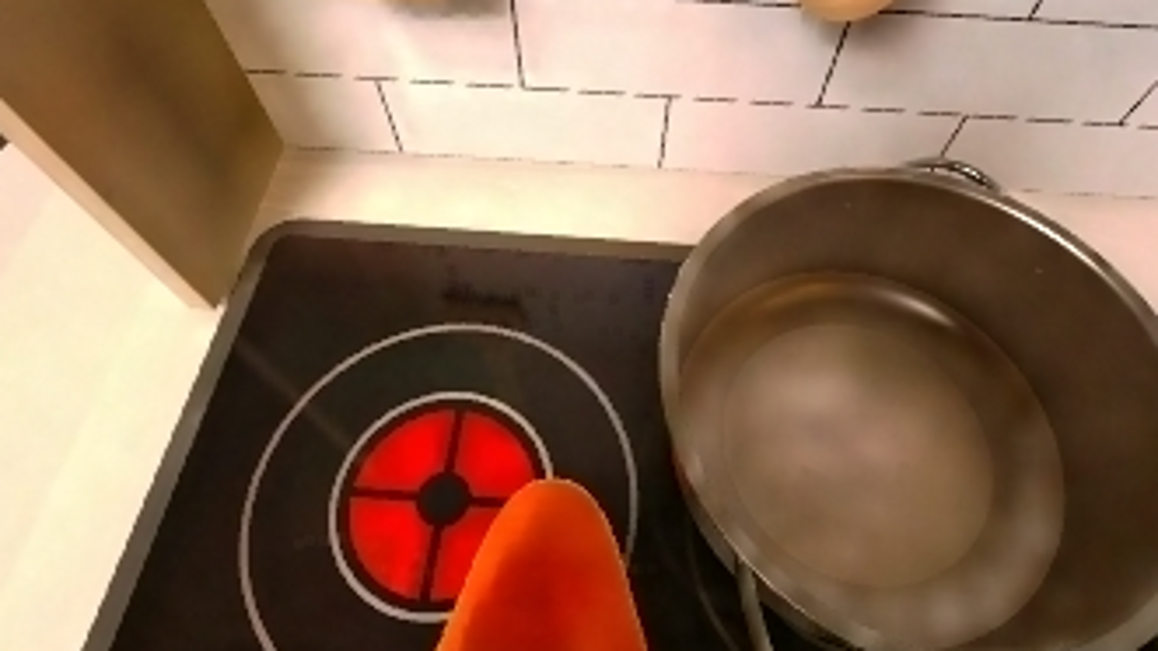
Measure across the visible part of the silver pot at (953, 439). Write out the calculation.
Physical size ≈ 12.1 cm
Edges: (703, 541), (1157, 317)
Apparent size = √((1157 - 703)² + (541 - 317)²) = 506 px
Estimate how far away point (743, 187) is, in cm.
25.3
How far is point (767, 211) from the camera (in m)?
0.18
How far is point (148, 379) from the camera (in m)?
0.21
